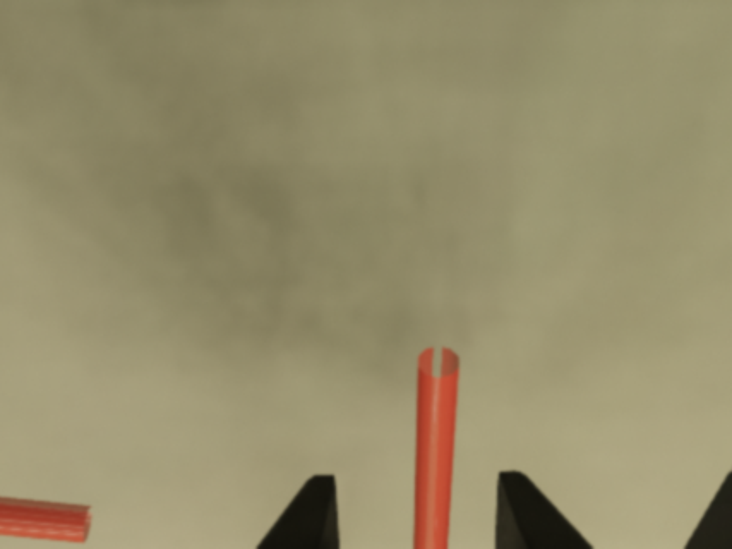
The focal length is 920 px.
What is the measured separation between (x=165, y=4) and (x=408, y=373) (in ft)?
0.190

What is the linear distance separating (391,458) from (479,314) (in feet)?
0.103

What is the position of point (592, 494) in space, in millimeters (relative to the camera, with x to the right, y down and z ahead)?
(35, 34, 141)

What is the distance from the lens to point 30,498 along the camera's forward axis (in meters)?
0.144

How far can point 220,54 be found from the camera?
9.3cm

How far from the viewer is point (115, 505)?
0.145 meters

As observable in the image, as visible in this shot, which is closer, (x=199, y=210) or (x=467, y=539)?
(x=199, y=210)

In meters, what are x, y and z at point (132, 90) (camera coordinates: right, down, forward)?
(-0.024, -0.019, 0.096)

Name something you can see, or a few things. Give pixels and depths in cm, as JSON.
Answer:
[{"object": "red rod", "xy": [26, 524], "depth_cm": 14.1}]

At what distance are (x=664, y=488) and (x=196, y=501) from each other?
0.237 feet

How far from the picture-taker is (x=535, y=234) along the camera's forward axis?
0.107m

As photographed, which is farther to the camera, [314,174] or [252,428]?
[252,428]

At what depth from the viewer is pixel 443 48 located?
0.302ft

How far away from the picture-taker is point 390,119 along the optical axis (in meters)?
0.098

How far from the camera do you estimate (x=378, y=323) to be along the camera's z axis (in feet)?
0.386

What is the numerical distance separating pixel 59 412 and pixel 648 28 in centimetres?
9.3

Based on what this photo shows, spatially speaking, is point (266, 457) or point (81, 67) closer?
point (81, 67)

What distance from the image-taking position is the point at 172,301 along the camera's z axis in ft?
0.380
